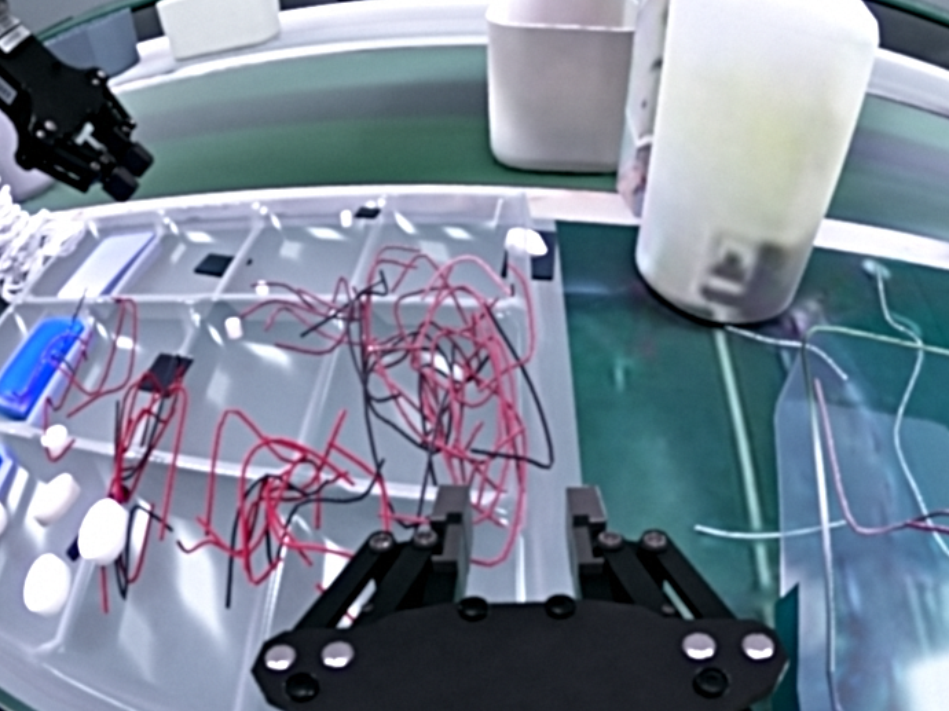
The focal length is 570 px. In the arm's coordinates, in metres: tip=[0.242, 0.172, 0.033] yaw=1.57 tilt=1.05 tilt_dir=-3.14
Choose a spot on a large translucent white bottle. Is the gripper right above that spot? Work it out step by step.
Large translucent white bottle: at (748, 168)
Going straight down, the gripper lands at: (518, 556)
Offset right in the picture ≈ 0.100 m
Offset up in the picture ≈ 0.140 m
Picture right, in the arm's axes = (cos(yaw), sin(yaw)) = (cos(1.57), sin(1.57)) = (0.001, 1.000)
Picture up, in the arm's axes = (-sin(yaw), cos(yaw)) = (-1.000, 0.001)
Move = offset right × picture right + offset up × picture up = 0.100 × (0.001, 1.000) + 0.140 × (-1.000, 0.001) = (-0.140, 0.100) m
New position = tip + move = (0.242, 0.172) + (-0.140, 0.100) = (0.102, 0.272) m
Length of the move = √((-0.140)² + 0.100²) = 0.172 m
Lined up (within 0.02 m)? 0.172 ≥ 0.02, so no
